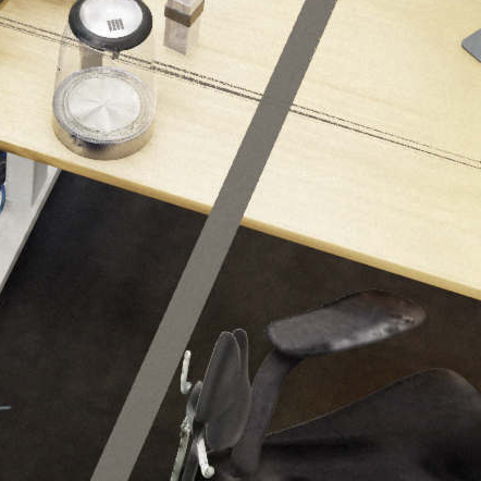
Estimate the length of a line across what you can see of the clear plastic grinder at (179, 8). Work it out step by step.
True span: about 6.3 cm
Endpoints: (164, 7), (203, 11)
Span in the image = sqrt((203 - 164)^2 + (11 - 7)^2) = 39 px
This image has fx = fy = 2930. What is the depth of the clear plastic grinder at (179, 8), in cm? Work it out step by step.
Depth = focal length * true span / span in the image = 2930 * 6.3 / 39 = 473.3 cm
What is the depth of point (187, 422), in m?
4.221
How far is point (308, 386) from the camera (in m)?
5.115
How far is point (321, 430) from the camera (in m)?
4.476
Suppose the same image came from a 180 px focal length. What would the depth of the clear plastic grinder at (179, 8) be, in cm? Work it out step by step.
Depth = focal length * true span / span in the image = 180 * 6.3 / 39 = 29.1 cm
